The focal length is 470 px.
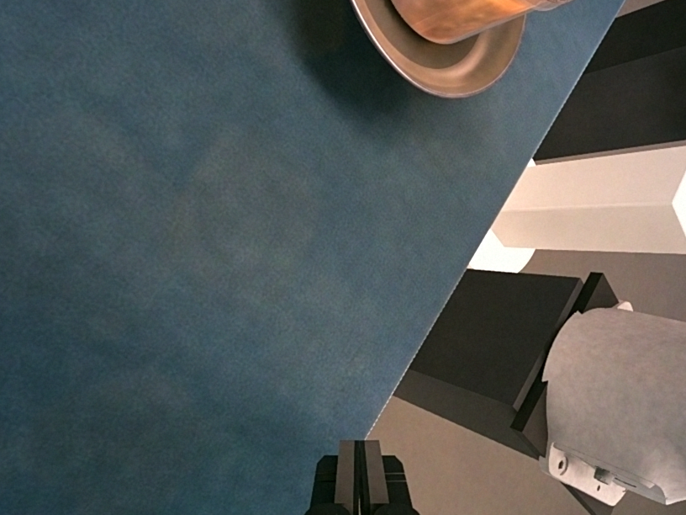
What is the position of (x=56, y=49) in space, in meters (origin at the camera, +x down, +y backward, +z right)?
(-0.085, -0.198, -0.117)

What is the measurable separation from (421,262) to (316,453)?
139 mm

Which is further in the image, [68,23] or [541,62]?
[541,62]

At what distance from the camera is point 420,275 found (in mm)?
316

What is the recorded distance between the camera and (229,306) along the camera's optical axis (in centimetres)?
24.2

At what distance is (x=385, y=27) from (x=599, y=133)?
0.63 m

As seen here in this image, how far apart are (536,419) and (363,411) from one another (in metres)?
0.18

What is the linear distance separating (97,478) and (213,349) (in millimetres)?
76

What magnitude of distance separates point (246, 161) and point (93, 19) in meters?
0.09

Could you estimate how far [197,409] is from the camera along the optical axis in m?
0.23

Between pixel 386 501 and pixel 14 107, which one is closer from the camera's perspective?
pixel 386 501

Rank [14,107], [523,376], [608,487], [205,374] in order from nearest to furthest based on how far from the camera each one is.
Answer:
[14,107] → [205,374] → [523,376] → [608,487]

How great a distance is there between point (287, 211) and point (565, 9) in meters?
0.31

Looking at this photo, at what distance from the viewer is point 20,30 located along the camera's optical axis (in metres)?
0.19

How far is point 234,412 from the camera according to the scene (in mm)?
246

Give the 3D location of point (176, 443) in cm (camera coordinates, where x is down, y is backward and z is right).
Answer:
(9.3, -23.0, -8.3)

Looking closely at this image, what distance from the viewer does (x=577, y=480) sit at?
41.9cm

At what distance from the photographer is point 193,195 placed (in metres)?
0.23

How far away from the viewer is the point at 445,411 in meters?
0.56

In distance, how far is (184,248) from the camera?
229mm

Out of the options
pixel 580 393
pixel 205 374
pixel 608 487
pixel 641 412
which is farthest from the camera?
pixel 608 487

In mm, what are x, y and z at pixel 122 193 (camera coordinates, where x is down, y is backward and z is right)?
(-28, -213, -99)

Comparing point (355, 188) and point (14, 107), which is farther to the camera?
point (355, 188)
